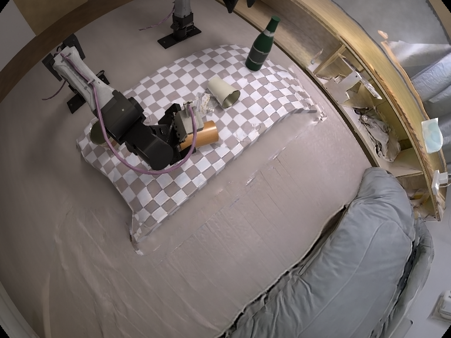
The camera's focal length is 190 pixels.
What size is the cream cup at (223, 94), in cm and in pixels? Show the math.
True size ≈ 11.9 cm
Endpoints: (207, 83), (235, 102)
Size in the image = √((235 − 207)² + (102 − 83)²) = 34 px
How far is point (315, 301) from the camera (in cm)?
52.2
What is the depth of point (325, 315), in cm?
47.4
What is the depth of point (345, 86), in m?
0.689
